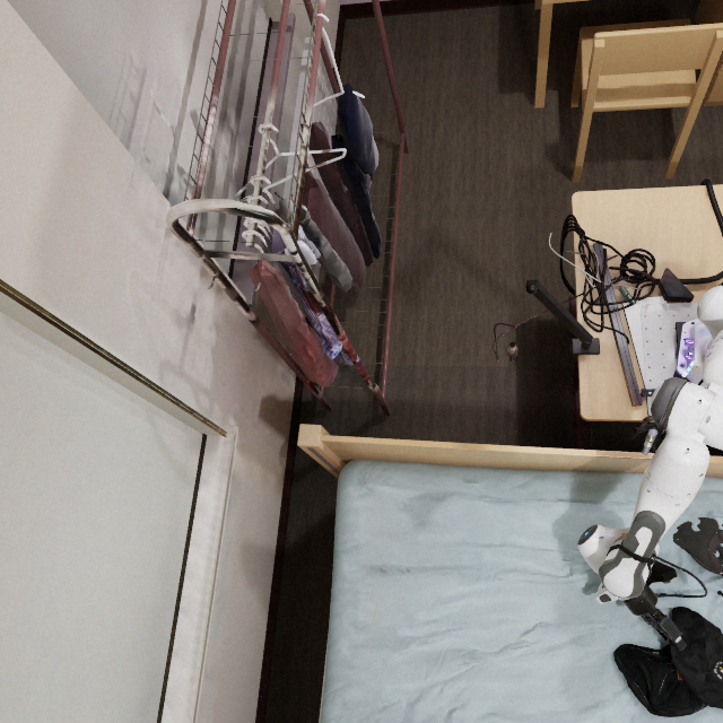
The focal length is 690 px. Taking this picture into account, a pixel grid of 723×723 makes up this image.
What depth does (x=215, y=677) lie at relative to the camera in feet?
7.241

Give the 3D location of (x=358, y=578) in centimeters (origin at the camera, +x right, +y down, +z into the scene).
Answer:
(-0.8, 62.4, 199.3)

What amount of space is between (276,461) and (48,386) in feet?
4.495

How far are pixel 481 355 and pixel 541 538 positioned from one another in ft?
3.834

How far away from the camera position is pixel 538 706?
1.813 meters

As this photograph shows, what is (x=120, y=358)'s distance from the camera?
1635 mm

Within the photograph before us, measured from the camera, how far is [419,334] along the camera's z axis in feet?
10.090

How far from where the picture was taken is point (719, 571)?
179.9 cm

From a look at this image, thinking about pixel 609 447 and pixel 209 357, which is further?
pixel 609 447

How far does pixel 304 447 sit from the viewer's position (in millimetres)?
1987

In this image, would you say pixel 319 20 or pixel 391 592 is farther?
pixel 391 592

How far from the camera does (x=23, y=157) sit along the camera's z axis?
4.255 ft

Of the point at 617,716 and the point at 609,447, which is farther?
the point at 609,447

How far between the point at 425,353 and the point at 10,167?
202.5cm

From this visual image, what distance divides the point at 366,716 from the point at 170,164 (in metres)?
1.635

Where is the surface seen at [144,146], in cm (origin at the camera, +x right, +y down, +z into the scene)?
(-58.4, -57.8, 186.4)

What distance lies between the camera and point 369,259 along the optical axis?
2.807m
